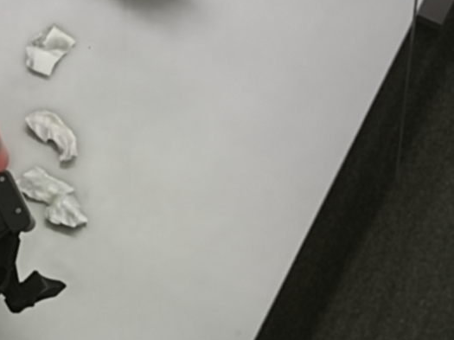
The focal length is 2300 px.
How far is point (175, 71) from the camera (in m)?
2.879
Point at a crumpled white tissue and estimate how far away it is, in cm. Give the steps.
Position in the image: (37, 60)
Endpoints: (31, 68), (62, 30)
Size in the image = √((62 - 31)² + (68 - 30)²) = 49 px
Real size ≈ 6.3 cm
Distance from the camera = focal length · real size / size in the image = 2300 · 6.3 / 49 = 295.7 cm
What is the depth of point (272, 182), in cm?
282.9
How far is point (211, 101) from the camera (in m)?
2.864
